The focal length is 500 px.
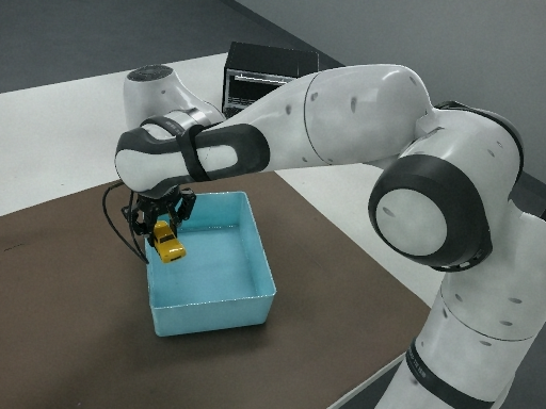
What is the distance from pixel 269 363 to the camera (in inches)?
37.63

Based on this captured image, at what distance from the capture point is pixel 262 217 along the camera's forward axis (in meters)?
1.279

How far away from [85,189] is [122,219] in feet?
0.526

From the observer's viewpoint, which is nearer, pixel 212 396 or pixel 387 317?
pixel 212 396

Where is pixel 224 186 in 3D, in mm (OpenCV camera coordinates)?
(-133, -48, 1358)

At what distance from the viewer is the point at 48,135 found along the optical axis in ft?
4.757

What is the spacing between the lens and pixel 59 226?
1.168m

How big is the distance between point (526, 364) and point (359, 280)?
1198 millimetres

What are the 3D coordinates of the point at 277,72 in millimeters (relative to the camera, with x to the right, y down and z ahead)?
(15, -403, 1521)

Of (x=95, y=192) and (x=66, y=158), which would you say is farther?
(x=66, y=158)

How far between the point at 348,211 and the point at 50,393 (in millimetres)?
824

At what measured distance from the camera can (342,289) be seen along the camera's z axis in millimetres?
1125

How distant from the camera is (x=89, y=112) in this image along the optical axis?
1.575 meters

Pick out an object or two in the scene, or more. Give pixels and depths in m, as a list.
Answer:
- yellow toy car (167, 250): 0.925 m

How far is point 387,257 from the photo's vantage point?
1226 millimetres

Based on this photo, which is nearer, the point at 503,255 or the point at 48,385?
the point at 503,255

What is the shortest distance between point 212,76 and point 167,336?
116.8cm

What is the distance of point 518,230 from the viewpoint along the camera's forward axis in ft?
1.570
